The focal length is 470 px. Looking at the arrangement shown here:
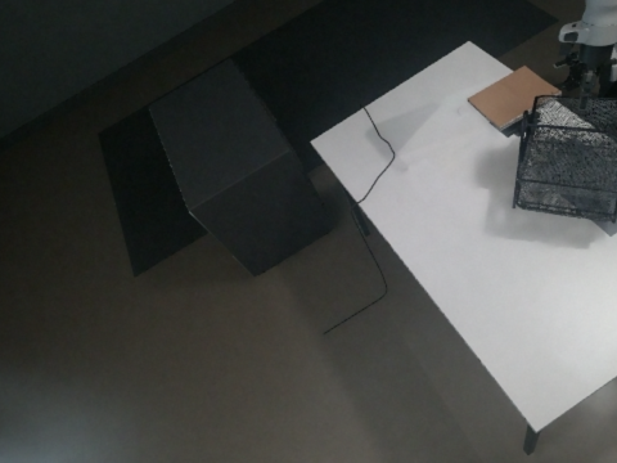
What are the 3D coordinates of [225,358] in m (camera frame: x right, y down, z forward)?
(-0.409, 0.628, 2.388)

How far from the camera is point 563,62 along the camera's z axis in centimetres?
159.7

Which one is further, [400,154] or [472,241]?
[400,154]

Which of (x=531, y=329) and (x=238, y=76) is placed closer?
(x=531, y=329)

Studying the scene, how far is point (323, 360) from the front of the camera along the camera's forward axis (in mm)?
2203

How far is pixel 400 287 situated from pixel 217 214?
3.015 ft

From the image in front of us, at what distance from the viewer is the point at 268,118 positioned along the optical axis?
2.164 m

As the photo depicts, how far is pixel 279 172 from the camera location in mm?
2084

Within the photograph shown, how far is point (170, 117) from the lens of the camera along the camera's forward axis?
241.3 centimetres

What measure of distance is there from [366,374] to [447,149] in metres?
1.055

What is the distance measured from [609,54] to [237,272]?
2.017 m

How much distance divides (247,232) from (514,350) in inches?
53.77

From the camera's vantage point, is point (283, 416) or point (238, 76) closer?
point (283, 416)

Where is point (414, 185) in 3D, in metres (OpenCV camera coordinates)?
(0.370, -0.159, 1.629)

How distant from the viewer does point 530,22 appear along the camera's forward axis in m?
2.868

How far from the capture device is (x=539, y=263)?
133.9cm

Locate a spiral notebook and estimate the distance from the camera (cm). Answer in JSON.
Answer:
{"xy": [500, 108], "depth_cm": 166.0}

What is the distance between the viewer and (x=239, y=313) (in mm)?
2496
